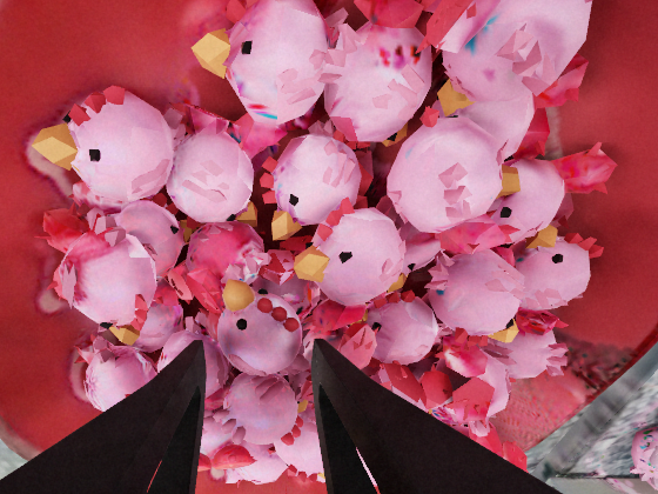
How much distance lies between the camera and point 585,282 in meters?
0.157

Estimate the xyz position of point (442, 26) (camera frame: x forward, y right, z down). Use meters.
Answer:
(0.096, 0.020, -0.042)

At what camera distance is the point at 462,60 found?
0.342ft

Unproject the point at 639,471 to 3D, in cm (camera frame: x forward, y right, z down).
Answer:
(24.1, 17.4, 13.7)

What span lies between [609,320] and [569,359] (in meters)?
0.023

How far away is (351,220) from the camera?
4.37 inches

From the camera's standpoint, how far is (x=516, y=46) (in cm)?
9.3

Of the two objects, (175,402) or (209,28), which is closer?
(175,402)

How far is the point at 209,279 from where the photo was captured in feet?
0.382

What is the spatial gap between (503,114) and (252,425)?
11.8 centimetres

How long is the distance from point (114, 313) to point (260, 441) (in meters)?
0.069

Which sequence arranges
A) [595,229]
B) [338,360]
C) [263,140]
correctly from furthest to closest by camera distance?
[595,229]
[263,140]
[338,360]

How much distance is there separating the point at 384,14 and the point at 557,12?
3.5 centimetres

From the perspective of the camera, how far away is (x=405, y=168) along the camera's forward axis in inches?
4.26

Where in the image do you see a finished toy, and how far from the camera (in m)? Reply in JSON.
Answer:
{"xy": [253, 338], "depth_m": 0.106}

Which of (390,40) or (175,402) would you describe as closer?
(175,402)

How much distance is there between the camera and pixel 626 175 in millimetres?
151

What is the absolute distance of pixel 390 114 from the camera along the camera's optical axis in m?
0.113
